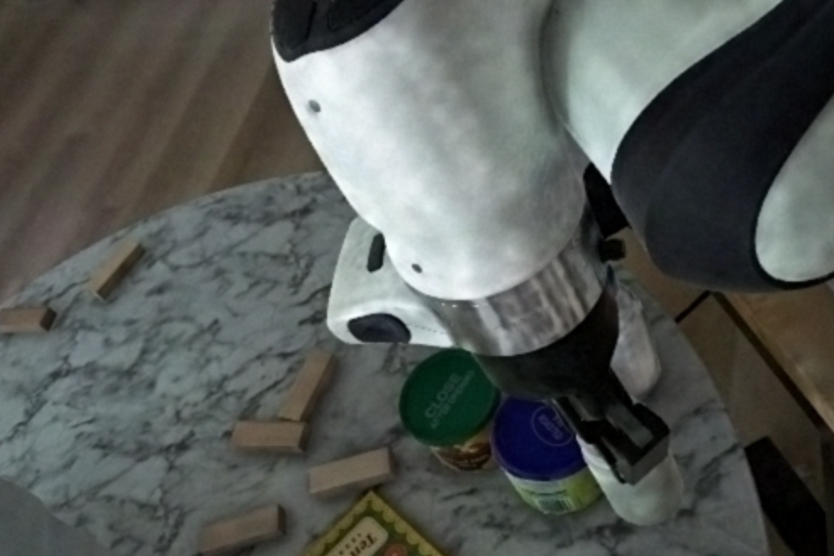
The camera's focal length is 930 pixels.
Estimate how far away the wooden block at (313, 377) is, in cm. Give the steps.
True span: about 7.6 cm
Edges: (292, 421), (326, 352)
Span in pixels = sqrt((326 - 292)^2 + (421 - 352)^2) = 77 px
Depth = focal length * true span / span in pixels = 930 * 7.6 / 77 = 91.8 cm
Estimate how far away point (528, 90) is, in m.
0.316
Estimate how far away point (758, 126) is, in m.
0.248
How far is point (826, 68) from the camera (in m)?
0.240
